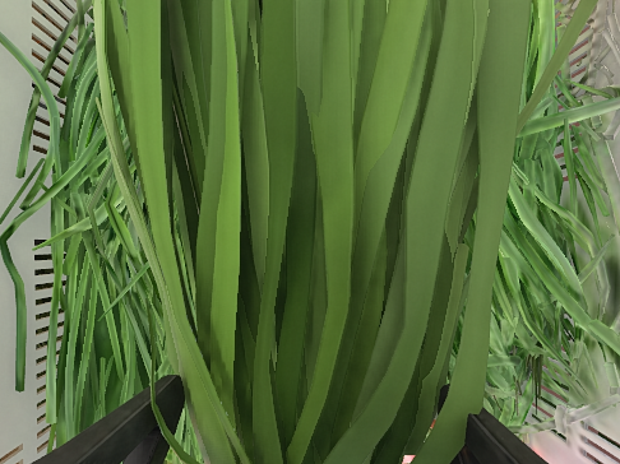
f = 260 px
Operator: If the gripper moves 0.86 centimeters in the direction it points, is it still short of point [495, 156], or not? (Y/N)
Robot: Y
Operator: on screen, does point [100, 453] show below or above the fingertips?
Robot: below
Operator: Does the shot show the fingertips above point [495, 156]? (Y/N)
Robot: N
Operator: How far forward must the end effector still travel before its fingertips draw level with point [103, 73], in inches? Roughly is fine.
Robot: roughly 1 inch
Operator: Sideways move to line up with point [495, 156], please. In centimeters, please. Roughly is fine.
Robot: right: 6 centimeters
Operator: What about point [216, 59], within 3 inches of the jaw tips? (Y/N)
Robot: N
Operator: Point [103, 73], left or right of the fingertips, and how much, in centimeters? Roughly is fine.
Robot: left: 6 centimeters
